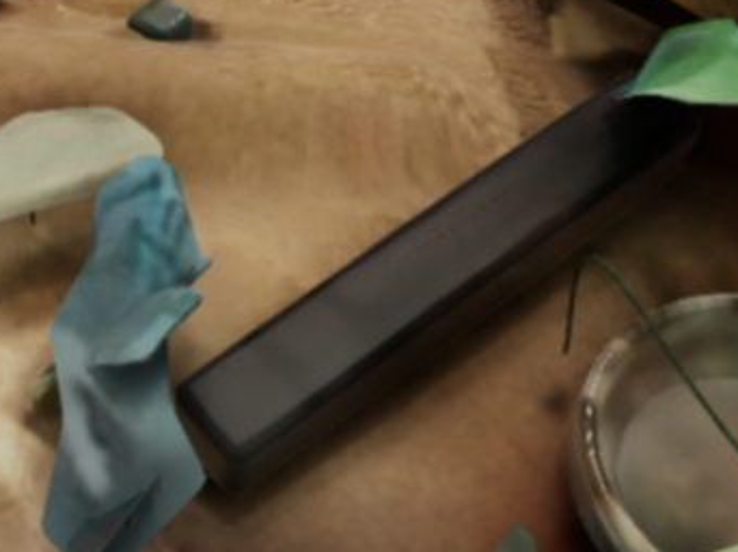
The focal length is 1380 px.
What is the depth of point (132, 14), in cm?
36.3
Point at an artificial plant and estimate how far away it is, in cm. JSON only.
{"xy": [723, 65], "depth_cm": 29.8}
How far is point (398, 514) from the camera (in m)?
0.297
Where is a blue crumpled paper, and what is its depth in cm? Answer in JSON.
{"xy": [98, 410], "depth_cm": 26.9}
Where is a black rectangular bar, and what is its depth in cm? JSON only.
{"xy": [331, 367], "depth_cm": 29.4}
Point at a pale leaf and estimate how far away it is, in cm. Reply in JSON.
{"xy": [76, 143], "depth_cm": 32.6}
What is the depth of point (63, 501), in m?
0.260
